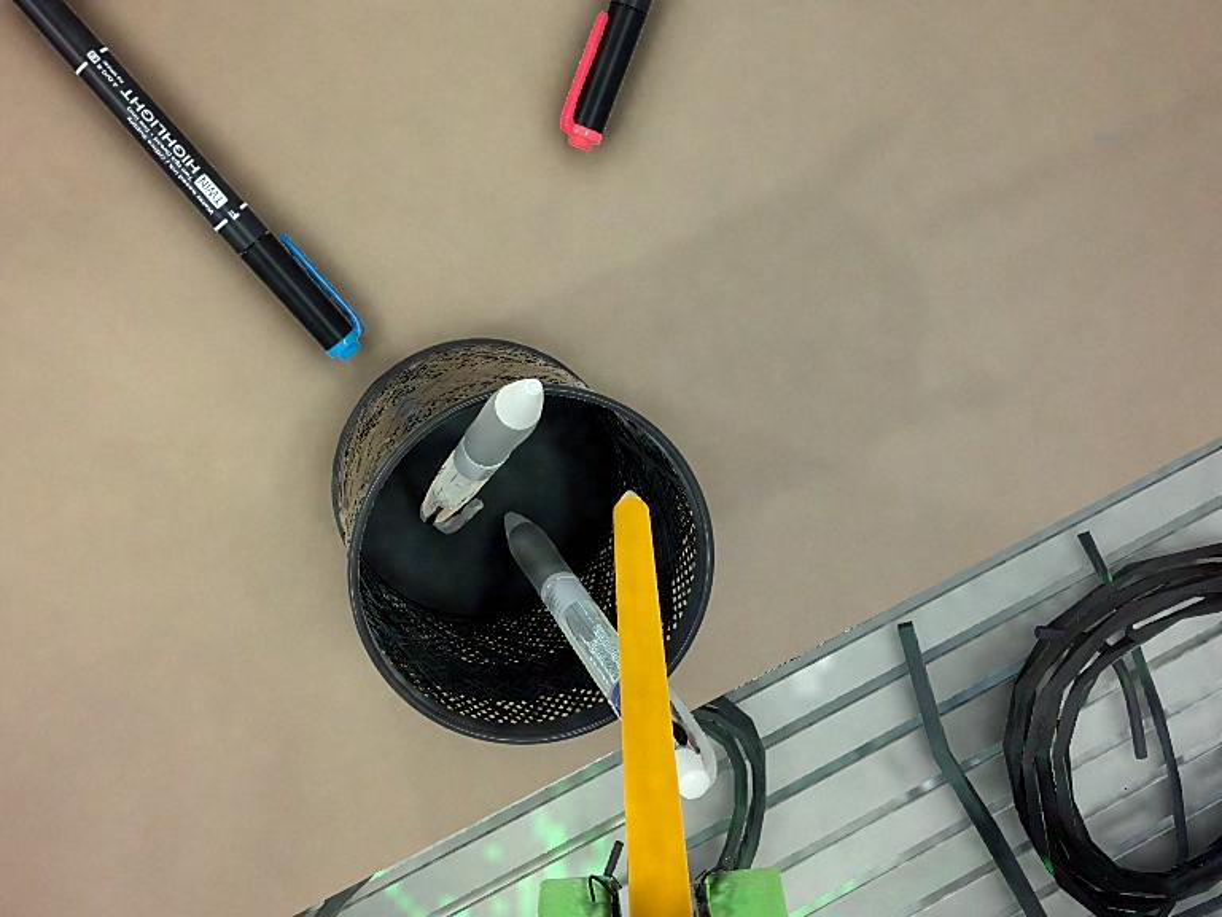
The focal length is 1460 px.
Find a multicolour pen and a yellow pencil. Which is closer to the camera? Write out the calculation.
Multicolour pen: pixel (470, 454), depth: about 32.1 cm
Yellow pencil: pixel (646, 771), depth: about 18.4 cm
Comparison: 18.4 < 32.1
Answer: yellow pencil
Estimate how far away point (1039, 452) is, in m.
0.456
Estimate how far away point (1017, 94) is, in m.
0.433
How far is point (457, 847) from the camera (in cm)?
59.3
